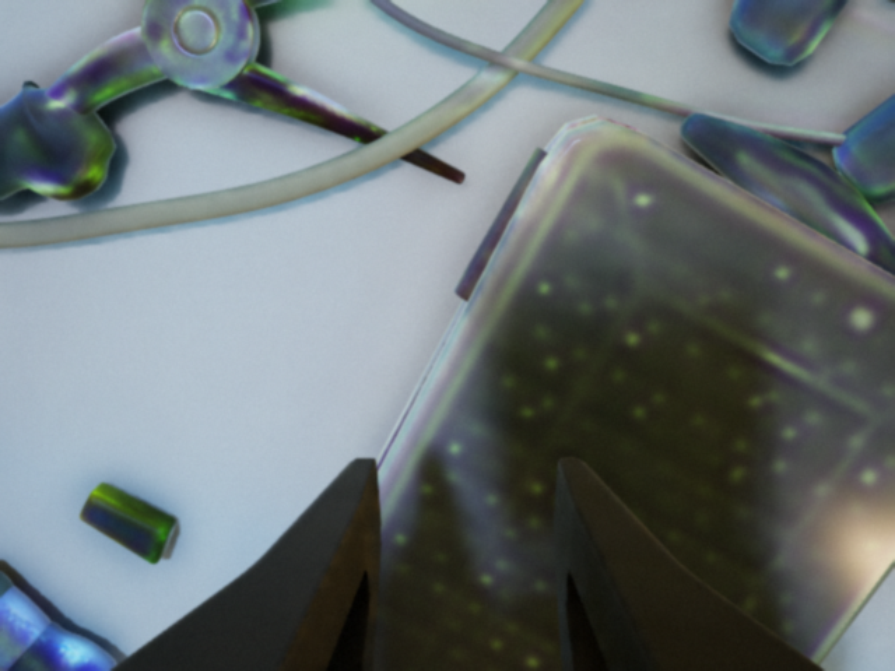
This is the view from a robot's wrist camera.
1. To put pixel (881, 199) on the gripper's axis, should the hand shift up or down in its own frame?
up
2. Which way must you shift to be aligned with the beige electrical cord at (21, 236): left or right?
left
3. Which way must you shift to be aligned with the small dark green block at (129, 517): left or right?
left
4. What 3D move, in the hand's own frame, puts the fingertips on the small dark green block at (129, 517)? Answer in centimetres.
7.2 centimetres to the left, 5.1 centimetres down, 4.9 centimetres forward
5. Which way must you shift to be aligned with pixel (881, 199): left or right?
right
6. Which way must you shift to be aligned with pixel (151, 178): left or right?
left
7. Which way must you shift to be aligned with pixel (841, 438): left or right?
right
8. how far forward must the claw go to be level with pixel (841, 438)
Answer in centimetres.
3.2 centimetres
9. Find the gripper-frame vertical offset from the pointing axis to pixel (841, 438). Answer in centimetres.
1.5 centimetres down
